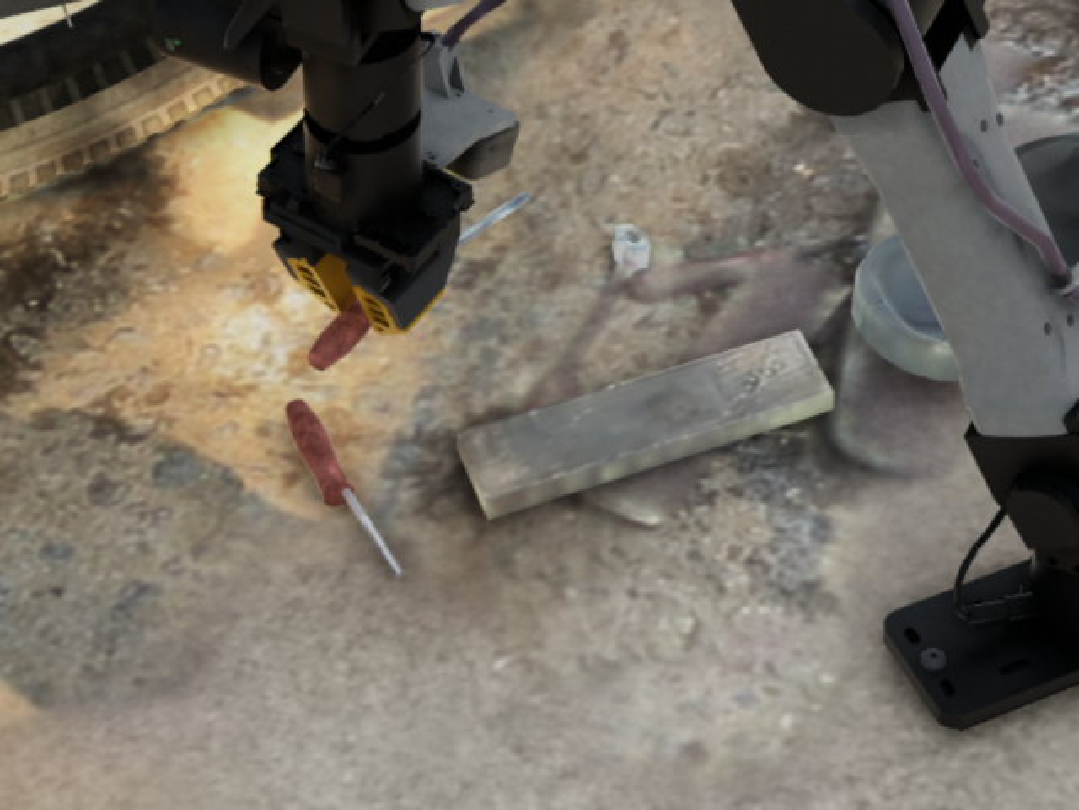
I need the length of the grey flat sharpening stone located at (735, 392). Report lengths in meters. Roughly is fine. Answer in a sentence. Answer: Lengthwise, the grey flat sharpening stone located at (735, 392) comes in at around 0.2 metres.
